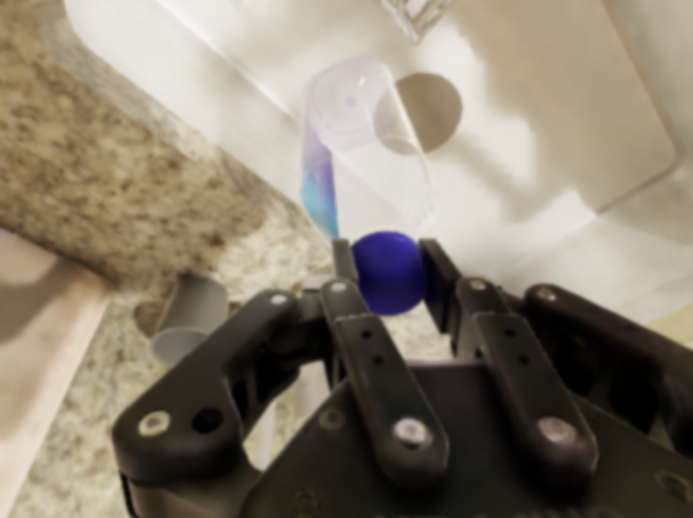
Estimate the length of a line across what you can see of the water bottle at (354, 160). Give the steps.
Real span ≈ 5.8 cm
Opposite edges: (300, 184), (415, 135)
Span in pixels = √((415 − 300)² + (184 − 135)²) = 125 px
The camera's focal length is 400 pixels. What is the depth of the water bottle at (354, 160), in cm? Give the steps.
Distance from the camera = focal length × real span / span in pixels = 400 × 5.8 / 125 = 18.6 cm
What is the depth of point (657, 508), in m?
0.06
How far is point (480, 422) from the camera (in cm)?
7.9
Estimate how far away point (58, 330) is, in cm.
29.0
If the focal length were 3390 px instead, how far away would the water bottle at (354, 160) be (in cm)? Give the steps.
Distance from the camera = focal length × real span / span in pixels = 3390 × 5.8 / 125 = 157.3 cm
